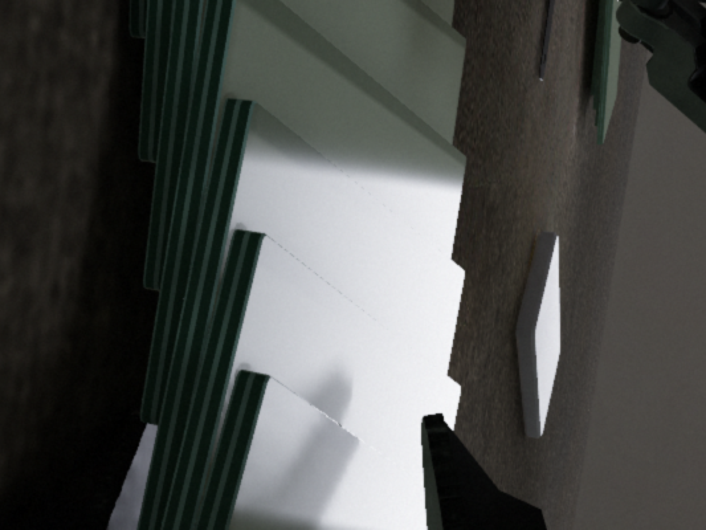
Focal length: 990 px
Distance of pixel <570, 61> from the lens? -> I'd say 622 millimeters.
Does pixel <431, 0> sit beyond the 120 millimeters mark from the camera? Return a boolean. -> True
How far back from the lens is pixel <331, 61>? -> 173 millimeters, roughly.
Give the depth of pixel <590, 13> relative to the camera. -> 684 millimeters from the camera.
